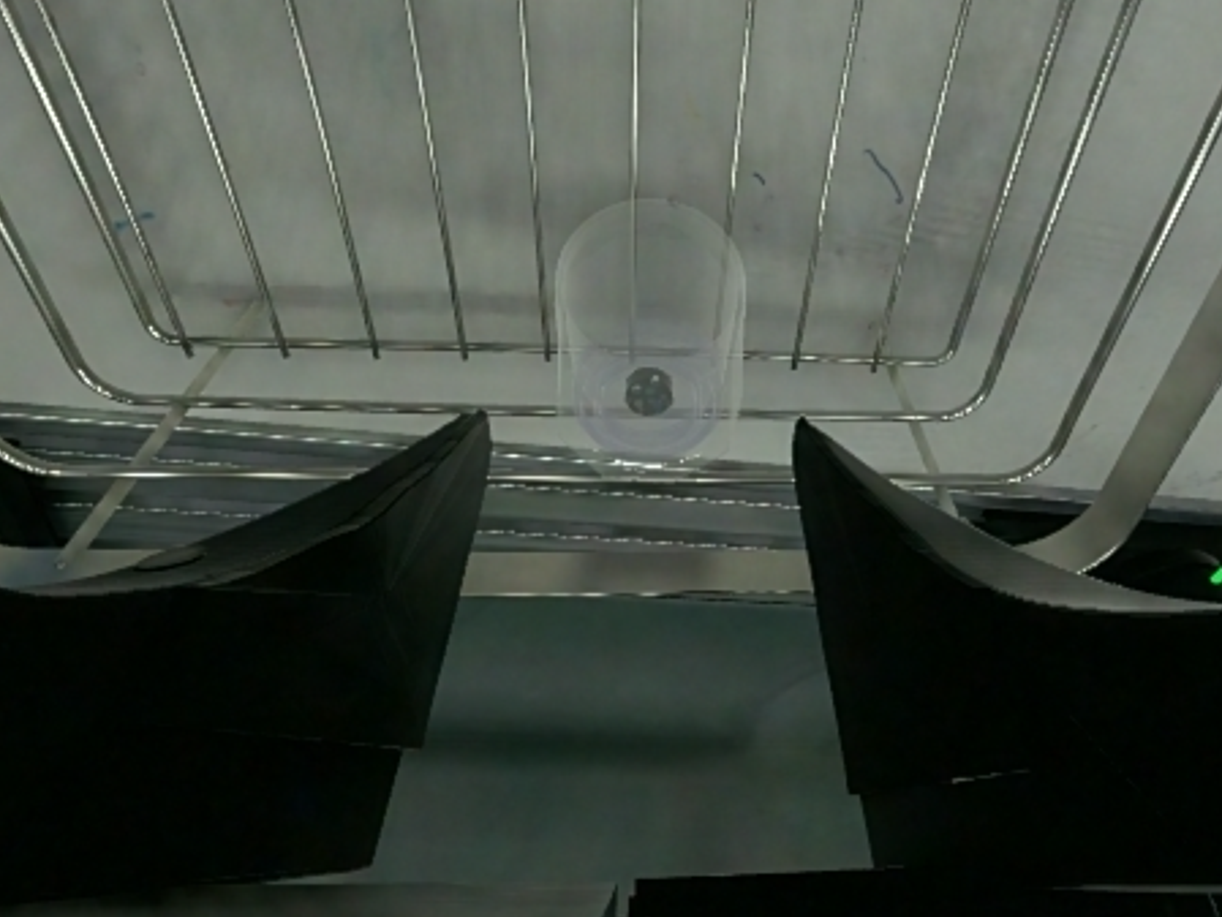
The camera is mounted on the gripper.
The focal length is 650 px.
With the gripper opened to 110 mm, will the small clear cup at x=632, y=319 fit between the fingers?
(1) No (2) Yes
2
